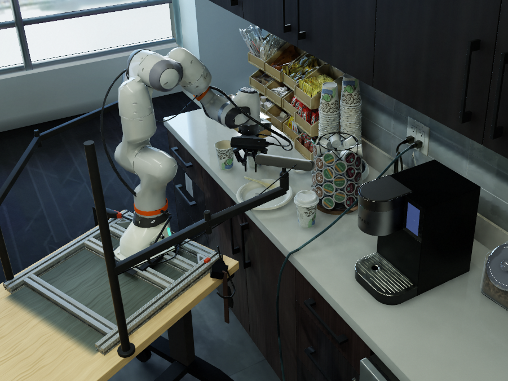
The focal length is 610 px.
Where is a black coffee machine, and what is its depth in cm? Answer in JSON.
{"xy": [400, 203], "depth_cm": 183.7}
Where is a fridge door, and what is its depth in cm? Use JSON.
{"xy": [374, 379], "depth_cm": 170.4}
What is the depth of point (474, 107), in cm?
153.2
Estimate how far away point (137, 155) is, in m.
2.057
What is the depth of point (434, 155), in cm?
227.0
